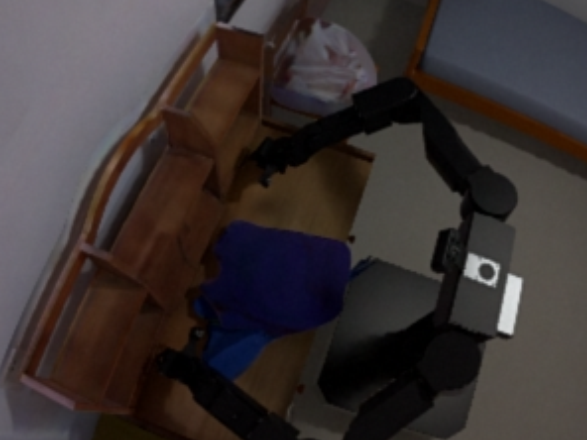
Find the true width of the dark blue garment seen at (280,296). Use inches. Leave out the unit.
12.7

